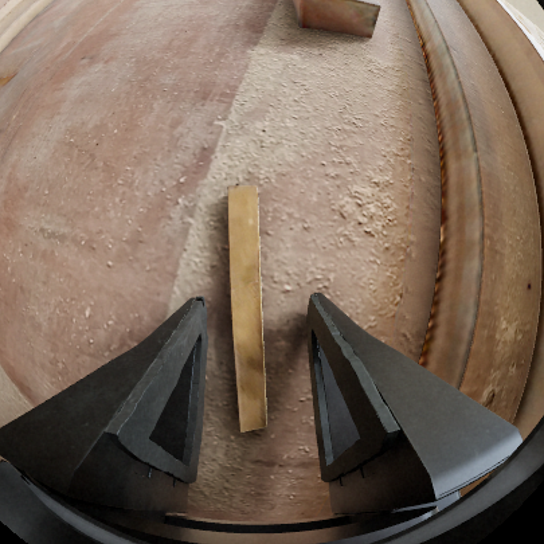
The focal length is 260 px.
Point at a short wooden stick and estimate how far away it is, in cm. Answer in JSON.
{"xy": [249, 273], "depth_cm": 9.7}
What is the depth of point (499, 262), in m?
0.071
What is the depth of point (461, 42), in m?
0.104
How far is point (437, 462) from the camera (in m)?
0.020
